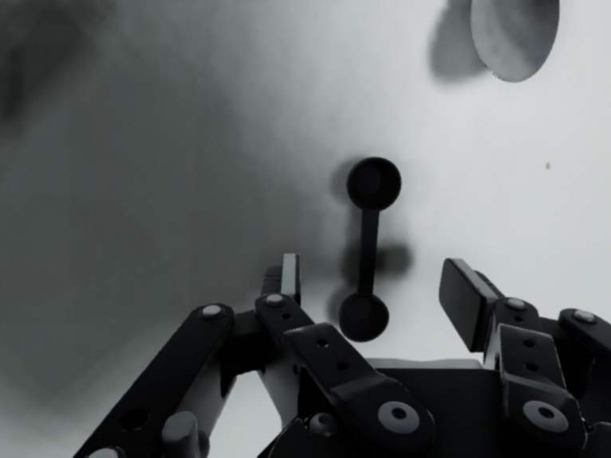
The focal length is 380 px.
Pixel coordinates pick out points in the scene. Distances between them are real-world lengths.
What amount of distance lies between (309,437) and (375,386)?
15 millimetres

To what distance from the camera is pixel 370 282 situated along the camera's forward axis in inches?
6.81

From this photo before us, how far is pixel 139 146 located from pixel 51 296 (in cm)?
7.7

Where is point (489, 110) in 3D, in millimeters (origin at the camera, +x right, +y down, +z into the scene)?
(84, -54, 168)

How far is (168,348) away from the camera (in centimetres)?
9.3

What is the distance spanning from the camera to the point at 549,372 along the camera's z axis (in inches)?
3.11

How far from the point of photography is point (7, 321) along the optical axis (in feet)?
0.555

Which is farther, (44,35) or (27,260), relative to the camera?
(27,260)

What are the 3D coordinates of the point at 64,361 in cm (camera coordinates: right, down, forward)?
(-10.9, 6.0, 17.8)

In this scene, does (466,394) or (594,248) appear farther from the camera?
(594,248)

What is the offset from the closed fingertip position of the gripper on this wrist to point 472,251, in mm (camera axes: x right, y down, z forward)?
(57, -7, 23)

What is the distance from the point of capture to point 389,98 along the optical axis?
16.1 centimetres

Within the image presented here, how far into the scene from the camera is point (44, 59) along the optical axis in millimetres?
142

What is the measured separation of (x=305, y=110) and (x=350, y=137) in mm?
22

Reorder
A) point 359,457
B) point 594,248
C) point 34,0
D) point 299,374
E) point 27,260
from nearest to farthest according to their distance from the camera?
point 359,457
point 299,374
point 34,0
point 27,260
point 594,248

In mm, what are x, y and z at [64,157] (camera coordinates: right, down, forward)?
(-94, -28, 152)

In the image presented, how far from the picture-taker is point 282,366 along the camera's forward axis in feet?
0.316

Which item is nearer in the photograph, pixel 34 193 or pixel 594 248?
pixel 34 193

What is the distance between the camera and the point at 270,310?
110 millimetres

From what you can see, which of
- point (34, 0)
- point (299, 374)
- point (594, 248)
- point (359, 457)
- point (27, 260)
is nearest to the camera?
point (359, 457)

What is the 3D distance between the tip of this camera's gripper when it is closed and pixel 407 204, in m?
0.038

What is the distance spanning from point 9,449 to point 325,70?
0.229 m

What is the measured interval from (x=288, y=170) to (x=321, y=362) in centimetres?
10.0

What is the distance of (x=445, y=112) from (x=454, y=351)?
12.9cm

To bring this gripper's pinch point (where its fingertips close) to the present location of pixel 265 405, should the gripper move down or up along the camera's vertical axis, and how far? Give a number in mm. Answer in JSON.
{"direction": "down", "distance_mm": 74}

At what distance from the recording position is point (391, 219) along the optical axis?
0.177 m

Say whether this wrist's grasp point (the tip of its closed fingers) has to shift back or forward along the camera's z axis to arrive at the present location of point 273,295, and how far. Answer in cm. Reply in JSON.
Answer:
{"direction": "back", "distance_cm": 4.9}
